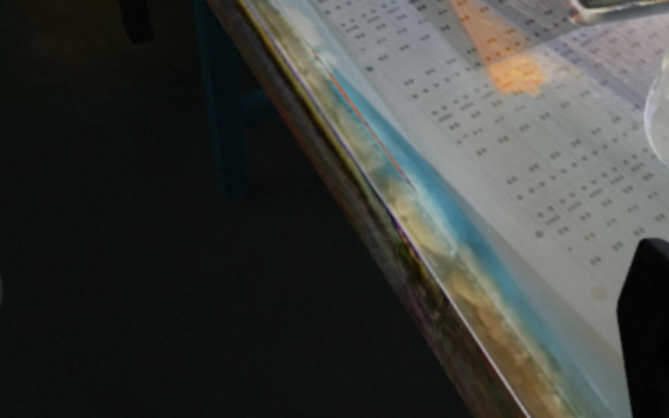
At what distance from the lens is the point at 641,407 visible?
110mm

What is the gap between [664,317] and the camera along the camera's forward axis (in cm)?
10.4

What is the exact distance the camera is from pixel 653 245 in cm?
10.9

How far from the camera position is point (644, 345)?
4.32 inches

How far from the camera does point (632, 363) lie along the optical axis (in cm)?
11.4

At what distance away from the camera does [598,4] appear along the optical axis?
34.7cm

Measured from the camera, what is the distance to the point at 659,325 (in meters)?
0.105
